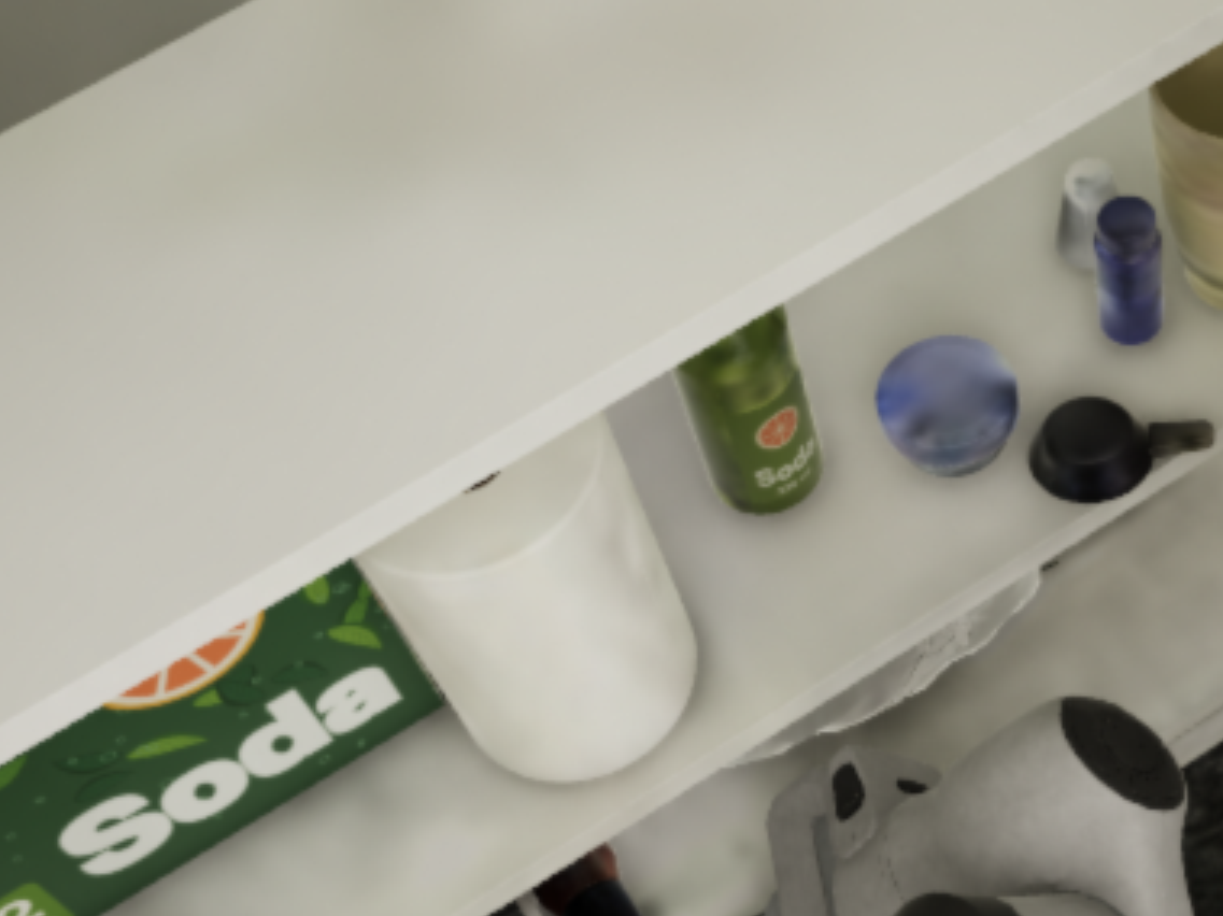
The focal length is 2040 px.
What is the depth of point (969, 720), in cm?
122.3
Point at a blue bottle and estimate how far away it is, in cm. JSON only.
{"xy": [1118, 295], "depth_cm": 99.3}
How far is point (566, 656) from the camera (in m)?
0.852
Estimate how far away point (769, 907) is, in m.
1.125
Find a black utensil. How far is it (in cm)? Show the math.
Location: (1105, 466)
Edges: (1029, 449), (1202, 449)
Size in the image = 1202 - 1029 = 173 px
Real size ≈ 8.3 cm
Depth = focal length · real size / size in the image = 2040 · 8.3 / 173 = 97.9 cm
